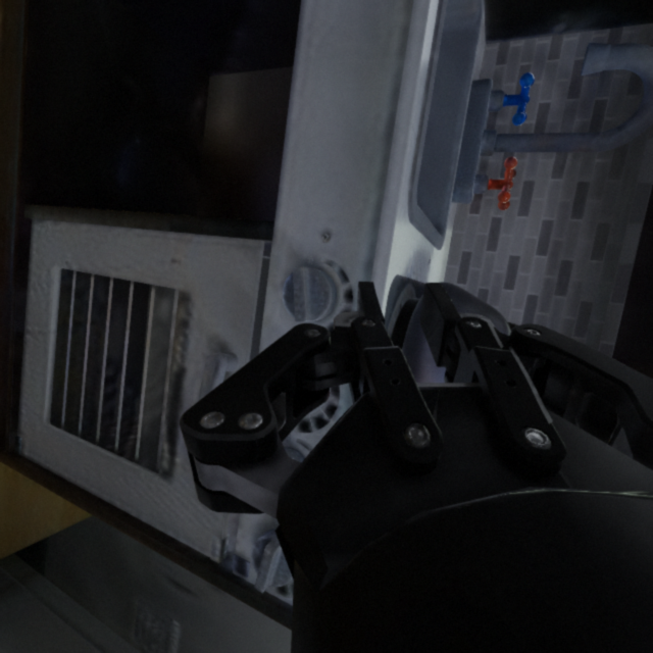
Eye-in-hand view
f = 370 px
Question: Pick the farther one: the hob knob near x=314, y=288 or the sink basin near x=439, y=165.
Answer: The sink basin.

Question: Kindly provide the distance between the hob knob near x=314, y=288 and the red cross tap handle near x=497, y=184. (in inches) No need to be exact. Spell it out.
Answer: Eleven inches.

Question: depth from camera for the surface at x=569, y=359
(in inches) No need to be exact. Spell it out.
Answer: Four inches.

